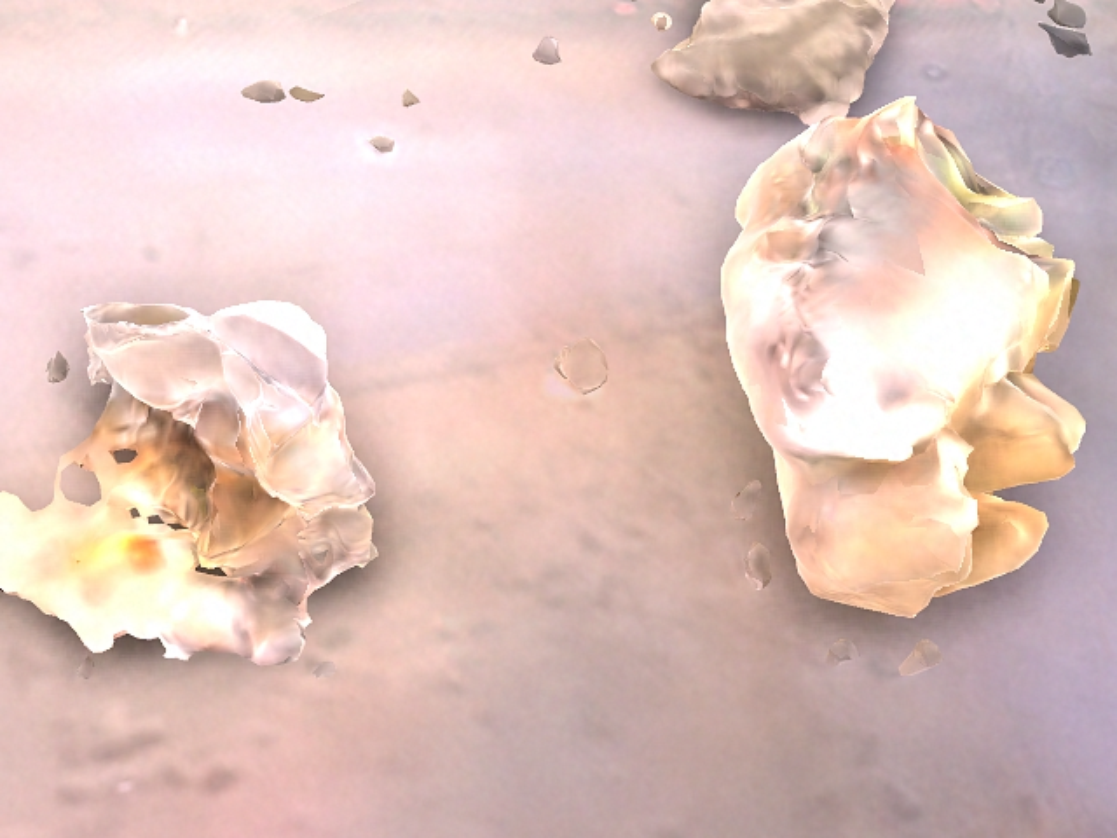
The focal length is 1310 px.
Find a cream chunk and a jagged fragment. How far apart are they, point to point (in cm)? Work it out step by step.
Cream chunk: at (850, 304), depth ≈ 19.5 cm
Jagged fragment: at (299, 519), depth ≈ 19.9 cm
Gap across the image ≈ 8.9 cm
Depth gap = 19.9 - 19.5 = 0.4 cm
Distance = √(gap across the image² + depth gap²) = √(8.9² + 0.4²) = 8.9 cm
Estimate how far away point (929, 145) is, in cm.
22.3
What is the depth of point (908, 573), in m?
0.19
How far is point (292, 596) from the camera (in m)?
0.21
